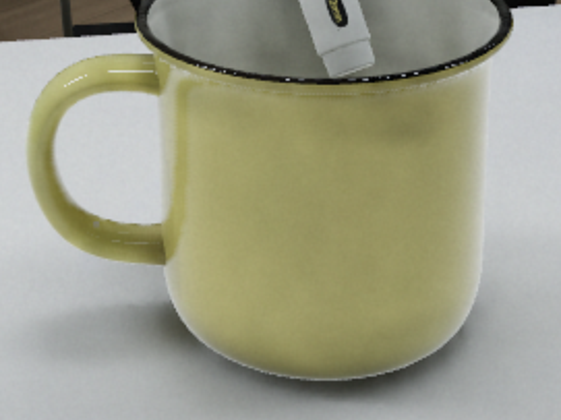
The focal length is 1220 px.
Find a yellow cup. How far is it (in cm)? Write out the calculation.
Position in the image: (311, 207)
Endpoints: (27, 126), (486, 185)
Span in pixels = √((486 - 27)² + (185 - 126)²) = 463 px
Real span ≈ 11.8 cm
Depth = focal length × real span / span in pixels = 1220 × 11.8 / 463 = 31.1 cm
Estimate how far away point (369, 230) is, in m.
0.290
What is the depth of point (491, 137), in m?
0.439
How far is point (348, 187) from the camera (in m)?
0.285
